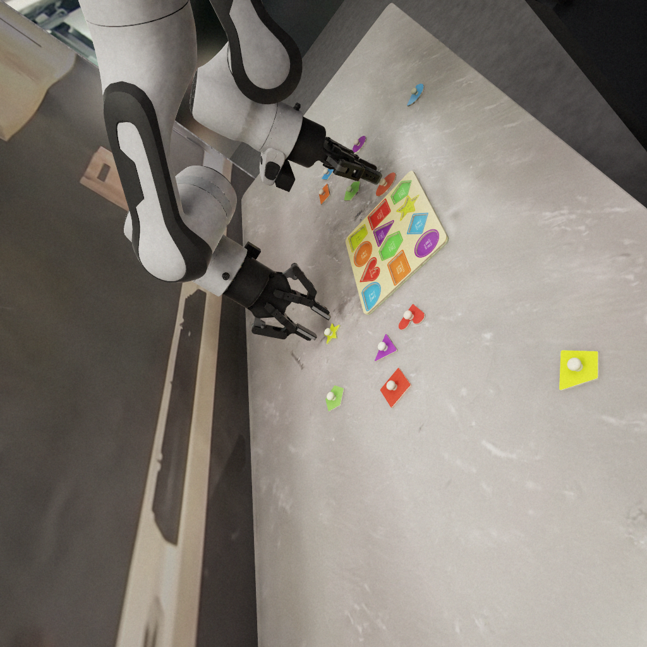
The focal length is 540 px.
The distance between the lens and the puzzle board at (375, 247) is 0.924 m.
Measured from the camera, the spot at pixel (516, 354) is 0.599 m away.
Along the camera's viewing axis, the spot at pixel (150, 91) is 0.562 m out.
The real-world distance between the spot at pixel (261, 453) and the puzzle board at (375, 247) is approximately 0.410 m.
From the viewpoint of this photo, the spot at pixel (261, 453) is 0.936 m away.
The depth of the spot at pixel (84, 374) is 0.850 m.
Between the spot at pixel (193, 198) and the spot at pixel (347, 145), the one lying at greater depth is the spot at pixel (347, 145).
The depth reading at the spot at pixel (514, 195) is 0.715 m.
